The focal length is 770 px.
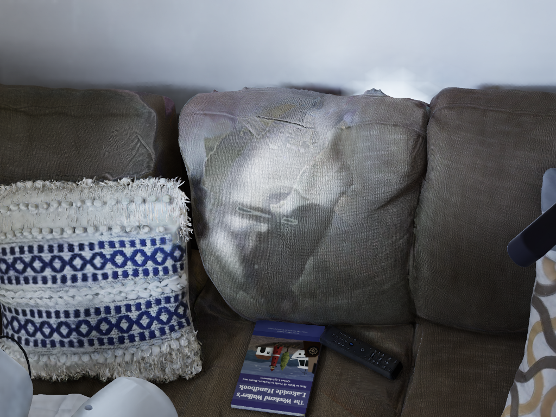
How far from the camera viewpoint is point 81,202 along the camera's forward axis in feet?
5.203

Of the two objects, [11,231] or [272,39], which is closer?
[11,231]

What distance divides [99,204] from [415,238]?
65.4 centimetres

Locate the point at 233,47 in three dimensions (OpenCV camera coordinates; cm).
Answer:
(-10.2, -36.8, 175.6)

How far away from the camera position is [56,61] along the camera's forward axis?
1.885 m

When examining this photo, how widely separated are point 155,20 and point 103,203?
0.452 meters

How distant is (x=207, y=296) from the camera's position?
1.825m

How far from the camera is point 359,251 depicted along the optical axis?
1.582m

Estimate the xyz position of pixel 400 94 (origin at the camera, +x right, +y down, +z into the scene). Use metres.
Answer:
(0.281, -0.262, 1.762)

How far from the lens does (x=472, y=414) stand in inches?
58.55

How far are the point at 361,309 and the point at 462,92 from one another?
19.79 inches

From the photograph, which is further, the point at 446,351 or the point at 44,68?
the point at 44,68

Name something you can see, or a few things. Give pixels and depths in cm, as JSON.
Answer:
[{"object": "black remote control", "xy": [332, 340], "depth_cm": 163.4}, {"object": "booklet", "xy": [267, 371], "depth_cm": 161.6}, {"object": "cushion", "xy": [281, 198], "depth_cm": 156.4}]

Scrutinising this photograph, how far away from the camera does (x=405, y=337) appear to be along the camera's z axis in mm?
1671

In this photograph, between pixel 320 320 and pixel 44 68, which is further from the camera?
pixel 44 68

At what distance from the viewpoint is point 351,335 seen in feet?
5.399

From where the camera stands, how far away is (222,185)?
160.2 cm

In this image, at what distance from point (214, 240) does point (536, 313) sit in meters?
0.665
